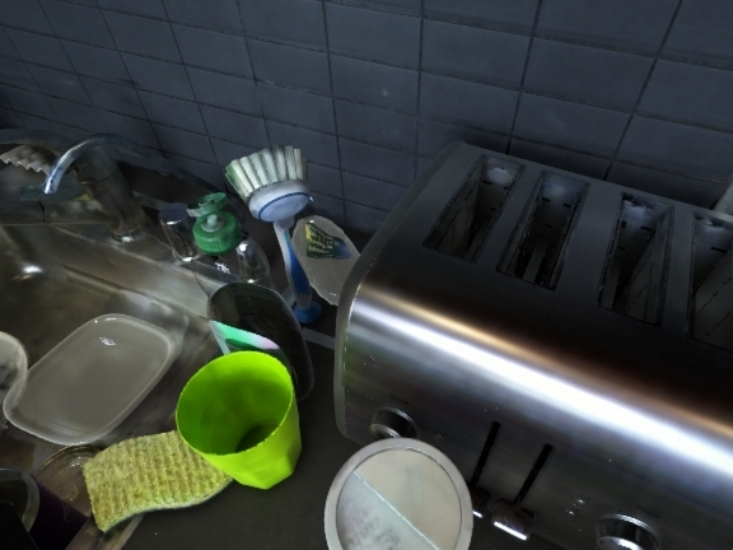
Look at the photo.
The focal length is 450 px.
In camera coordinates, the faucet seen at column 54, row 145 has a depth of 20.3 inches.
Seen from the camera, the translucent lid seen at column 139, row 355 lies at a depth of 25.3 inches.
The direct distance between the faucet seen at column 54, row 145 and the green cup seen at column 216, row 416 works out to 13.7 inches.
The distance from the camera to the green cup seen at column 216, row 416 is 15.9 inches.
The distance from the camera to the surface at column 481, row 163 is 15.6 inches.
Looking at the surface at column 475, row 446 and the surface at column 650, row 133, what sits nearer the lens is the surface at column 475, row 446.
By my estimate, the yellow sponge seen at column 150, row 485 is 16.0 inches from the camera.
